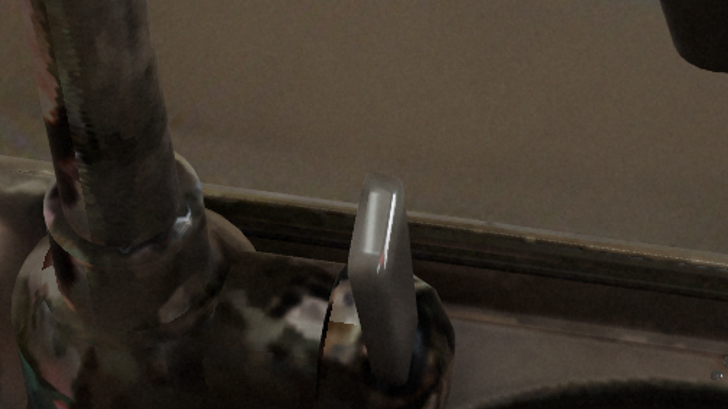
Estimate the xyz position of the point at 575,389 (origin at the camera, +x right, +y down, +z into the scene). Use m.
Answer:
(0.037, 0.032, 0.880)

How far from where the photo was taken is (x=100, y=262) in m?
0.819

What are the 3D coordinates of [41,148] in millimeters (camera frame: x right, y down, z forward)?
(-58, -10, 909)

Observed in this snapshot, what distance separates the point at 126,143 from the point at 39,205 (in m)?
0.108

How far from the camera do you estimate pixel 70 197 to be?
81.2 cm

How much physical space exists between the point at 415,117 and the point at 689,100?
1.93 inches

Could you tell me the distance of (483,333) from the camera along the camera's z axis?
2.912 feet

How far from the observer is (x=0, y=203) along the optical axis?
35.48 inches

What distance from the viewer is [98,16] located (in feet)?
2.520

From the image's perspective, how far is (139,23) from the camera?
0.777 meters

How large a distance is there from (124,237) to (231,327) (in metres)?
0.029

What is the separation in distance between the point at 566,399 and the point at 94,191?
0.113 meters

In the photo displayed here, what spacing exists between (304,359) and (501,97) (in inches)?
3.72

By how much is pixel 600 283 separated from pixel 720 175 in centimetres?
3.1

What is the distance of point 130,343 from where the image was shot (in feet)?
2.733

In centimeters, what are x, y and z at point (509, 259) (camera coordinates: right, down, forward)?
(2.5, 1.0, 88.8)

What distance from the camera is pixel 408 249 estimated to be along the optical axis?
31.29 inches

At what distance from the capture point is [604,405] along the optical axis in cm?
87.9
